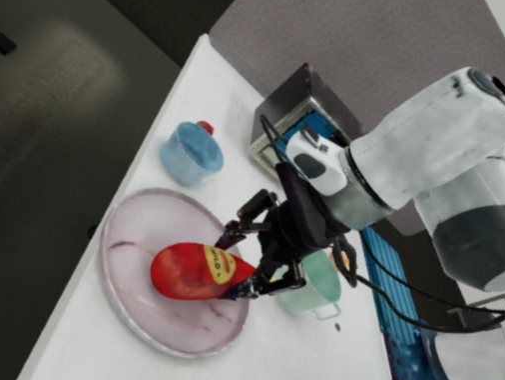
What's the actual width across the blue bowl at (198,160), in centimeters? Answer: 9.9 centimetres
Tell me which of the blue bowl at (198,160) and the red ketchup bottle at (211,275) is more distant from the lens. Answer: The blue bowl
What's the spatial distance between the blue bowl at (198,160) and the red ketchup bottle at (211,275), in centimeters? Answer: 31.3 centimetres
